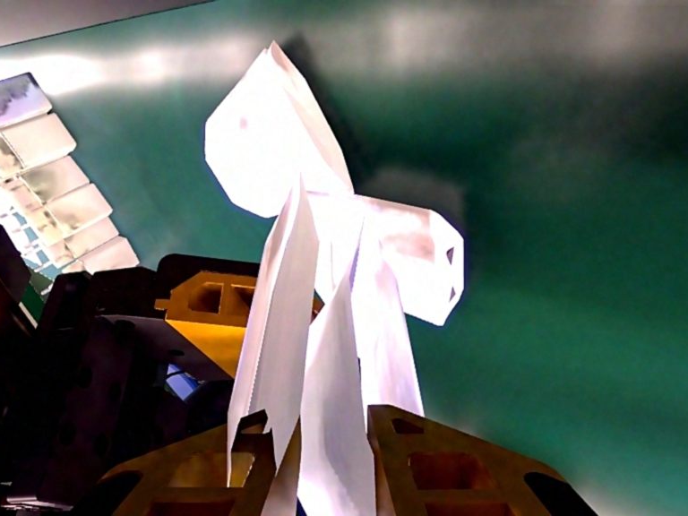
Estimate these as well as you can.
3D distance between the white packet at <336, 348> and the white charger at <77, 203> = 46.4 cm.
camera range to the spot at pixel <463, 468> = 7.3 cm.
larger camera distance the white charger at <77, 203> or the white packet at <336, 348> = The white charger.
distance from camera to the spot at pixel <571, 514> = 5.7 cm.
the spot at pixel <514, 457> or the spot at pixel <278, 246> farther away = The spot at pixel <278, 246>.
more distant of the spot at pixel <302, 149> / the spot at pixel <244, 313> = The spot at pixel <302, 149>.
distance the spot at pixel <88, 182> to the spot at pixel <514, 457> = 52.5 cm.
camera-to-spot at pixel <88, 182> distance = 48.3 cm.
